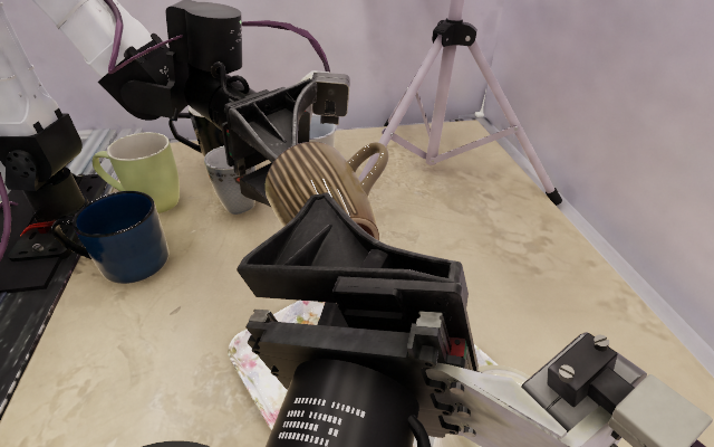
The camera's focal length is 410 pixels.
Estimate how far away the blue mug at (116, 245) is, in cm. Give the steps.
True span: about 11.6 cm
Edge pixels: (94, 198), (135, 282)
Span in pixels = sqrt((135 - 94)^2 + (282 - 198)^2) = 93 px
Distance from the camera = focal length * true span / span in pixels = 410 * 11.6 / 93 = 51.1 cm
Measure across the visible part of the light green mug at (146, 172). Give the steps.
True span: about 10.9 cm
Edge pixels: (111, 185), (176, 163)
Span in pixels = sqrt((176 - 111)^2 + (185 - 163)^2) = 69 px
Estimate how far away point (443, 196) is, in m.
0.68
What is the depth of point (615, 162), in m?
0.58
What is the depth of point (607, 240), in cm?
61.6
